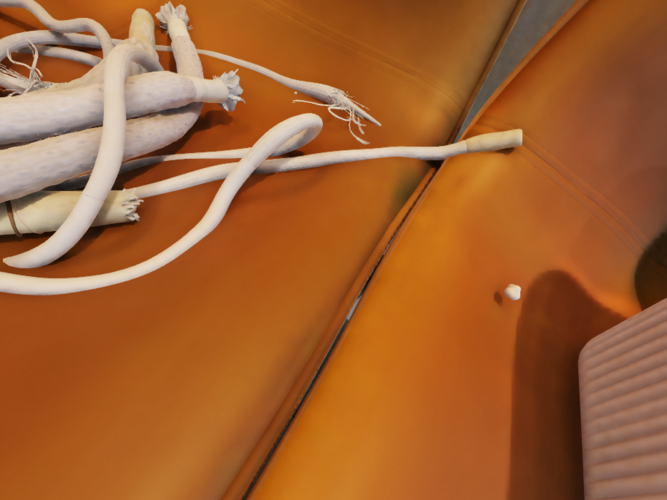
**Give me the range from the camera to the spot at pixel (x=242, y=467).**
~90 millimetres

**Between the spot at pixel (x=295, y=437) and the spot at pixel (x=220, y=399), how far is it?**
~23 millimetres

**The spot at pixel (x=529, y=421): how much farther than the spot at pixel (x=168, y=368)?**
~36 millimetres

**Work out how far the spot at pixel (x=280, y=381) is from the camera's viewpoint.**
~103 millimetres

